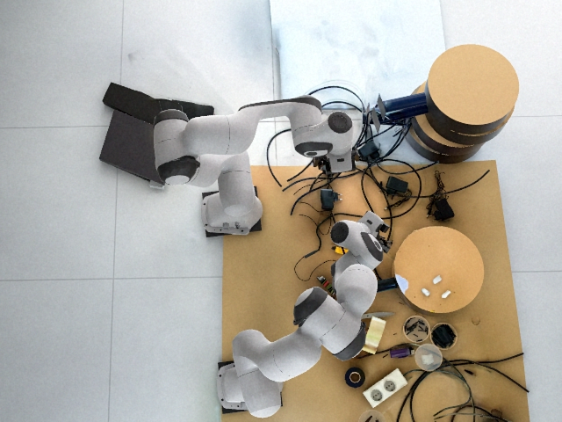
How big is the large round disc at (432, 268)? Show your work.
Real span ≈ 30.5 cm
Opposite edges: (396, 251), (478, 291)
Span in pixels = √((478 − 396)² + (291 − 251)²) = 91 px
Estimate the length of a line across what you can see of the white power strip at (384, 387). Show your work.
Real span ≈ 14.6 cm
Opposite edges: (367, 400), (402, 375)
Span in pixels = √((402 − 367)² + (400 − 375)²) = 43 px
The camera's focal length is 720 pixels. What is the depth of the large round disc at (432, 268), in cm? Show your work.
Distance = focal length × real span / span in pixels = 720 × 30.5 / 91 = 241.3 cm
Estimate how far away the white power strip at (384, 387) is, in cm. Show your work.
Distance = focal length × real span / span in pixels = 720 × 14.6 / 43 = 244.5 cm
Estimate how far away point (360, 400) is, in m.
2.42
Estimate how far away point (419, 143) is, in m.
2.61
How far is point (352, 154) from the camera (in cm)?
226.5
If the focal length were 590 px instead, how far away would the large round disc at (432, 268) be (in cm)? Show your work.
Distance = focal length × real span / span in pixels = 590 × 30.5 / 91 = 197.7 cm
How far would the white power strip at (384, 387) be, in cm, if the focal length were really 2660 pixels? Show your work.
Distance = focal length × real span / span in pixels = 2660 × 14.6 / 43 = 903.2 cm
